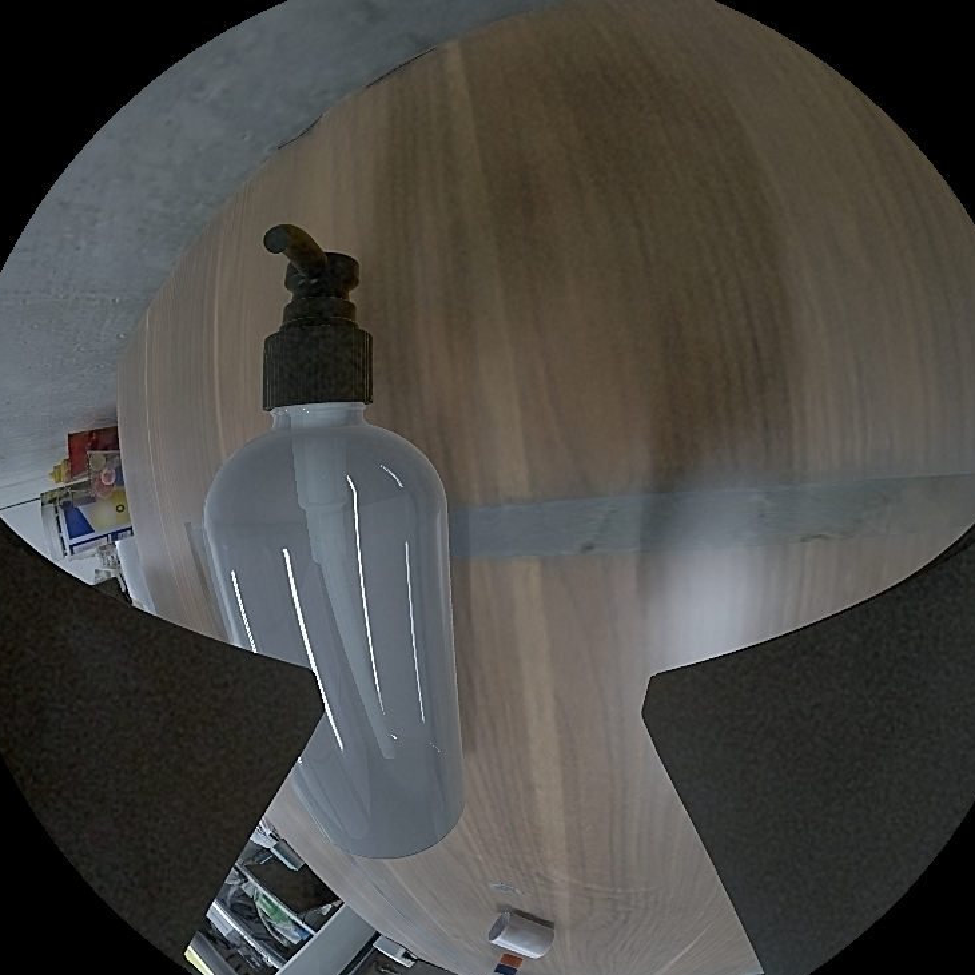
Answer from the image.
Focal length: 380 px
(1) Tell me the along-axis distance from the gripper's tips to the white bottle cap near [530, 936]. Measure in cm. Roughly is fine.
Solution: 2cm from the fingertips.
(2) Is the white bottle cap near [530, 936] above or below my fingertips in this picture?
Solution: In the picture, the white bottle cap near [530, 936] is below the fingertips.
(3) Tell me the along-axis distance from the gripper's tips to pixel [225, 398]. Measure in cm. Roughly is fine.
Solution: 12cm from the fingertips.
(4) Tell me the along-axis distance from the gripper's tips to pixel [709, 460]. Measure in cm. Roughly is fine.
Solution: 3cm from the fingertips.
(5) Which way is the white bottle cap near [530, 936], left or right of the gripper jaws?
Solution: Right, that's it.
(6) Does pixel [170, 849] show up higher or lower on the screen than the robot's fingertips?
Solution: In the image, pixel [170, 849] appears lower than the robot's fingertips.
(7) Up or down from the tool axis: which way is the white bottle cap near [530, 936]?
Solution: Move the gripper down.
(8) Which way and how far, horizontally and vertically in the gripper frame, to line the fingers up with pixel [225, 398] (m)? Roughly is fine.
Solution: You'd move 0.15m left and 0.08m up.
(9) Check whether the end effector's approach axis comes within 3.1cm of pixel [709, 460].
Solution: No.
